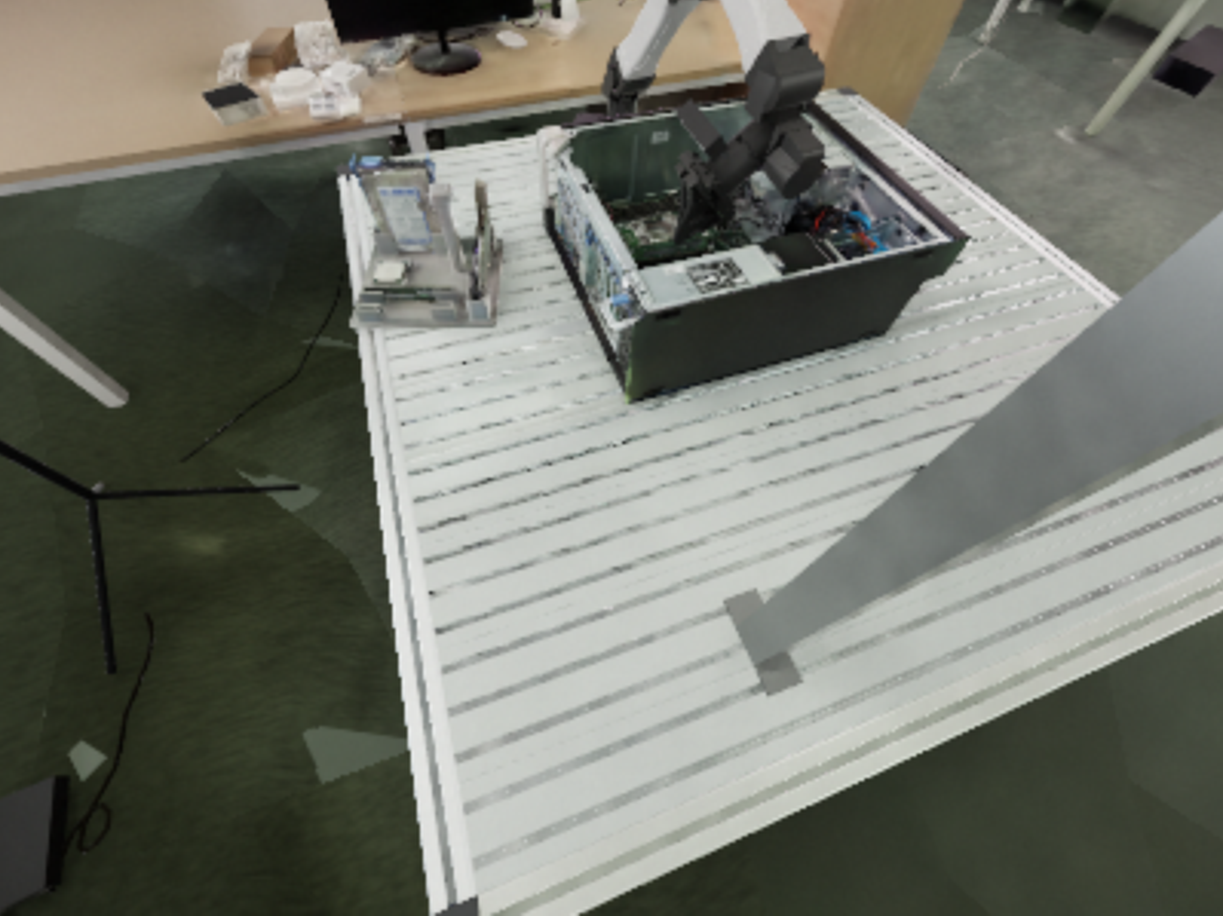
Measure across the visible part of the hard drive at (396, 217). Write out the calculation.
Physical span ≈ 14.6 cm
Endpoints: (391, 159), (400, 250)
Apparent span = √((400 − 391)² + (250 − 159)²) = 91 px
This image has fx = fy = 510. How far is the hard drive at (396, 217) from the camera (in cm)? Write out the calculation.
Distance from the camera = focal length × physical span ÷ apparent span = 510 × 14.6 ÷ 91 = 81.8 cm
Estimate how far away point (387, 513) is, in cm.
61.3
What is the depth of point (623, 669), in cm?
52.5
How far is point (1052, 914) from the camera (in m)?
1.05
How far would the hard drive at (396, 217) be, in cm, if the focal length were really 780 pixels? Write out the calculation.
Distance from the camera = focal length × physical span ÷ apparent span = 780 × 14.6 ÷ 91 = 125.1 cm
